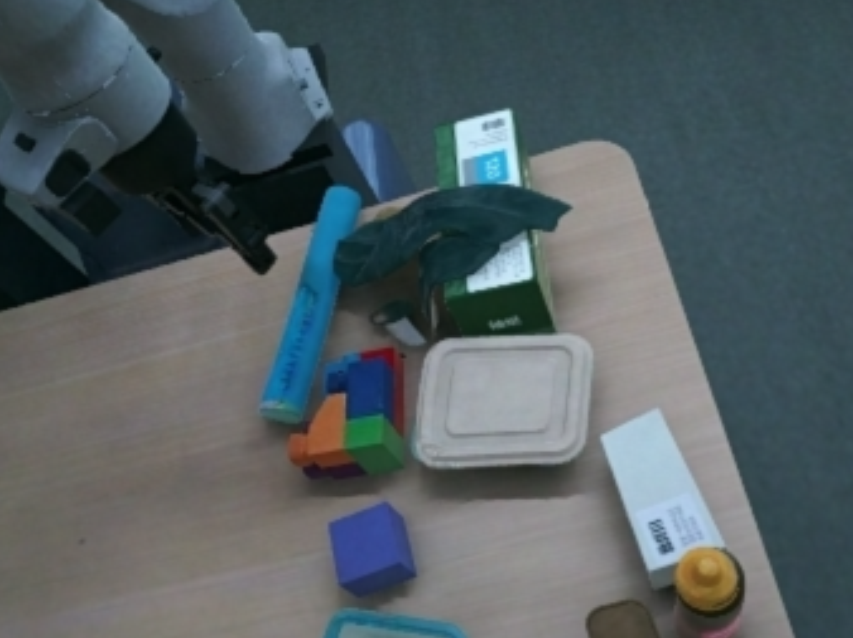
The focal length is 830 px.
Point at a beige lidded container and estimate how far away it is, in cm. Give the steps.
Position in the image: (468, 377)
Endpoints: (416, 404), (590, 398)
Size in pixels = √((590 − 416)² + (404 − 398)²) = 174 px
Real size ≈ 16.4 cm
Depth = focal length × real size ÷ size in pixels = 830 × 16.4 ÷ 174 = 78.2 cm
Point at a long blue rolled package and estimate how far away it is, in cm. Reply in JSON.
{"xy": [301, 351], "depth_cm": 86.8}
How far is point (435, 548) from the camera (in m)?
0.766
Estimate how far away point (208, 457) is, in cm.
88.0
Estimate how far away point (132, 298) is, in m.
1.028
